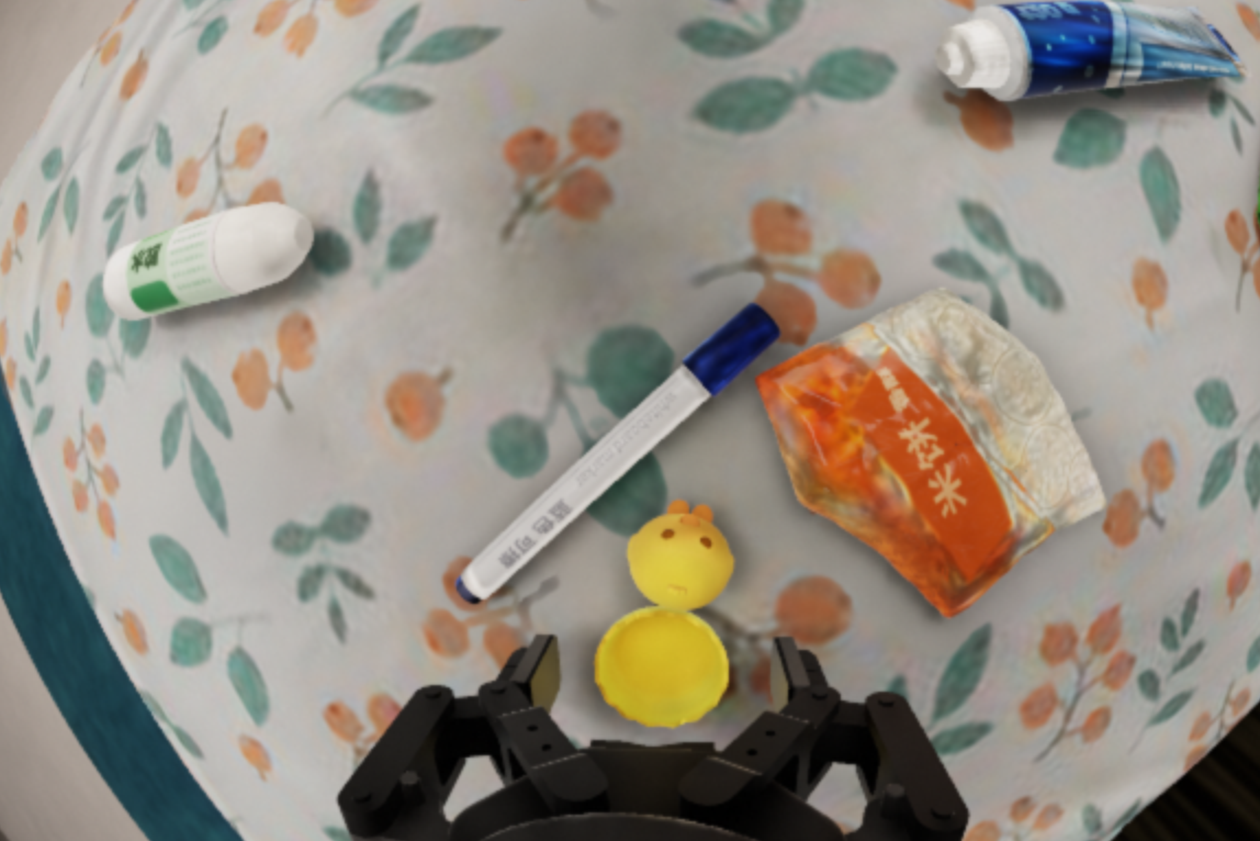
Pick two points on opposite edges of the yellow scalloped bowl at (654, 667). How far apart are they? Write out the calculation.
True size ~ 4.8 cm
Opposite edges: (595, 667), (728, 667)
Size in the image = 728 - 595 = 133 px
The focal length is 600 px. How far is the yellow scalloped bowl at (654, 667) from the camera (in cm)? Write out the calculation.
Distance = focal length * true size / size in the image = 600 * 4.8 / 133 = 21.7 cm
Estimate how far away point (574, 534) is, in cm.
21.4
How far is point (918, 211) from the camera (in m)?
0.20
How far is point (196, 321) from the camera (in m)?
0.20
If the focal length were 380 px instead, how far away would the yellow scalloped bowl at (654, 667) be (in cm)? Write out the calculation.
Distance = focal length * true size / size in the image = 380 * 4.8 / 133 = 13.7 cm
